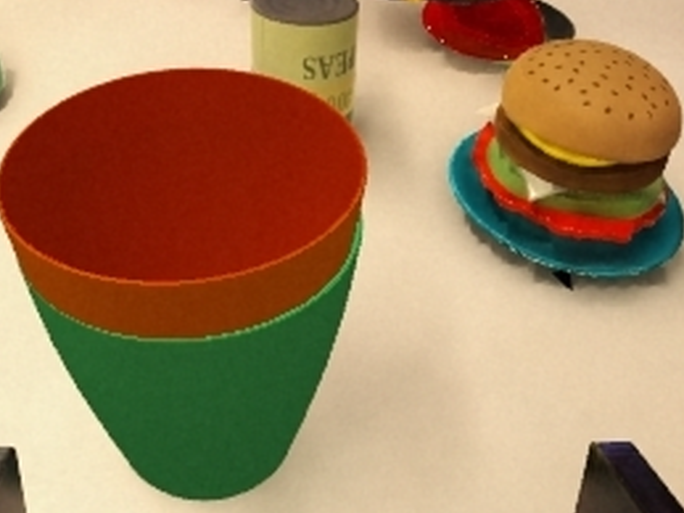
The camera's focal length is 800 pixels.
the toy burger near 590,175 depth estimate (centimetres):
27.2
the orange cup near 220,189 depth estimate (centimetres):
21.0
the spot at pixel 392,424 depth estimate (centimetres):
23.3
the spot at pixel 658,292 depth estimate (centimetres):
28.9
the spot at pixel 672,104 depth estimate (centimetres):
26.7
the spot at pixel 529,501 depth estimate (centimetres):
21.7
